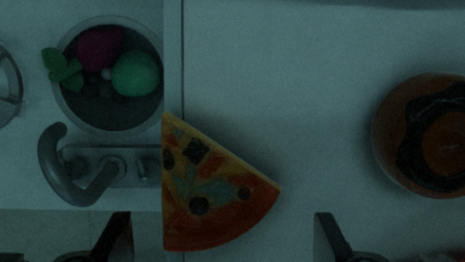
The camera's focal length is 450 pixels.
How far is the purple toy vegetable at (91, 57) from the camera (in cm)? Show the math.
True size ≈ 9.9 cm
Edges: (48, 75), (121, 45)
Apparent size = √((121 − 48)² + (75 − 45)²) = 79 px
Distance = focal length × true size ÷ apparent size = 450 × 9.9 ÷ 79 = 56.4 cm
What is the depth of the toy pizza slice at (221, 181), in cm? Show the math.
True size ≈ 5.5 cm
Edges: (161, 181), (274, 181)
Apparent size = 274 − 161 = 113 px
Distance = focal length × true size ÷ apparent size = 450 × 5.5 ÷ 113 = 21.9 cm
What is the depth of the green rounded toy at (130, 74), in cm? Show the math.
True size ≈ 6.4 cm
Edges: (110, 74), (159, 74)
Apparent size = 159 − 110 = 49 px
Distance = focal length × true size ÷ apparent size = 450 × 6.4 ÷ 49 = 58.8 cm
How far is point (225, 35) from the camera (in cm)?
21.5
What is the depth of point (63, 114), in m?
0.60
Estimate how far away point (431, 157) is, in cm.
20.3
